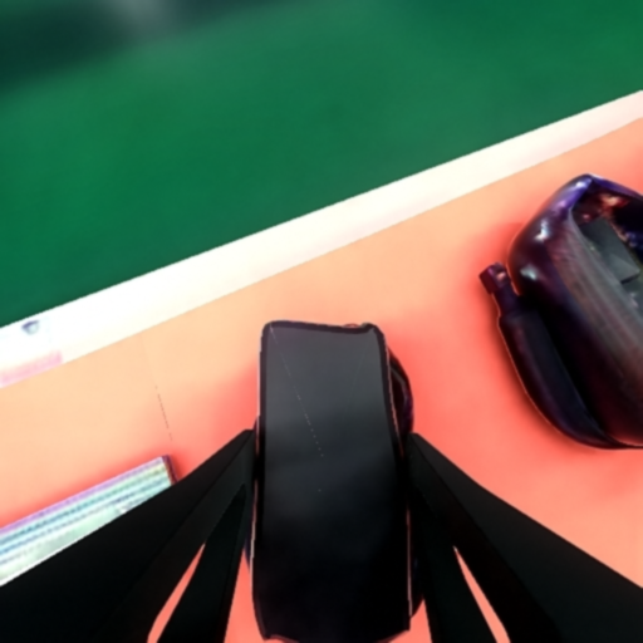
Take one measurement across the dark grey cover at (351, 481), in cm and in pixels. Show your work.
Real size ≈ 4.1 cm
Edges: (254, 481), (405, 481)
Size in pixels = 405 - 254 = 151 px
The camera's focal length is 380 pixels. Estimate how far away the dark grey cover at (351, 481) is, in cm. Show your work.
Depth = focal length * real size / size in pixels = 380 * 4.1 / 151 = 10.3 cm
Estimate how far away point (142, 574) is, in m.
0.05
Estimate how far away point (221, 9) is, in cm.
24.8
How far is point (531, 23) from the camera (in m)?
0.24
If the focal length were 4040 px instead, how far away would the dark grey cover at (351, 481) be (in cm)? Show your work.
Depth = focal length * real size / size in pixels = 4040 * 4.1 / 151 = 109.7 cm
